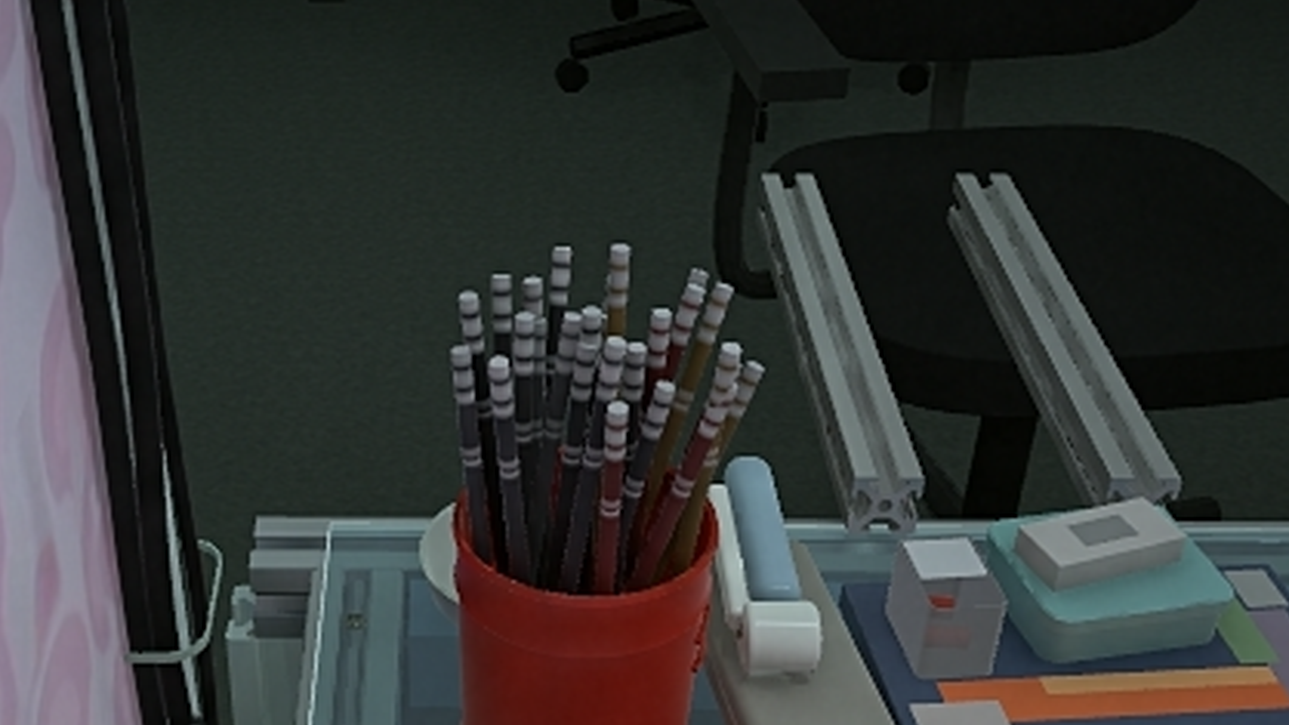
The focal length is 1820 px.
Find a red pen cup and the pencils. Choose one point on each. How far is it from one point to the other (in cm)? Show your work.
Red pen cup: at (531, 658), depth ≈ 58.8 cm
Pencils: at (612, 513), depth ≈ 55.0 cm
Difference in the image plane ≈ 5.1 cm
Depth difference = 58.8 − 55.0 = 3.8 cm
Distance = √(difference in the image plane² + depth difference²) = √(5.1² + 3.8²) = 6.4 cm
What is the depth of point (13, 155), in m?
0.41
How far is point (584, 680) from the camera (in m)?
0.59
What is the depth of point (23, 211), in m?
0.42
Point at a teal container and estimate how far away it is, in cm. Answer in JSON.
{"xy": [1191, 596], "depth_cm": 69.8}
